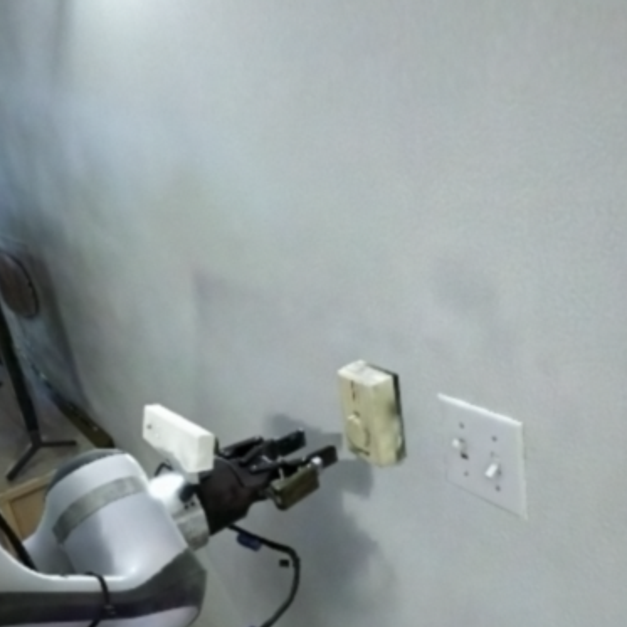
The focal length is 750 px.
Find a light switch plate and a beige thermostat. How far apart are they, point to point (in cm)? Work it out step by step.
Light switch plate: pixel (454, 421), depth: about 81.3 cm
Beige thermostat: pixel (360, 379), depth: about 88.4 cm
Offset across the image: about 10.5 cm
Depth offset = 88.4 - 81.3 = 7.1 cm
Distance = sqrt(offset across the image^2 + depth offset^2) = sqrt(10.5^2 + 7.1^2) = 12.7 cm
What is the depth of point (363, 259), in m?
0.862
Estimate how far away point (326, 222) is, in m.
0.899
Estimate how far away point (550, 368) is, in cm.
68.0
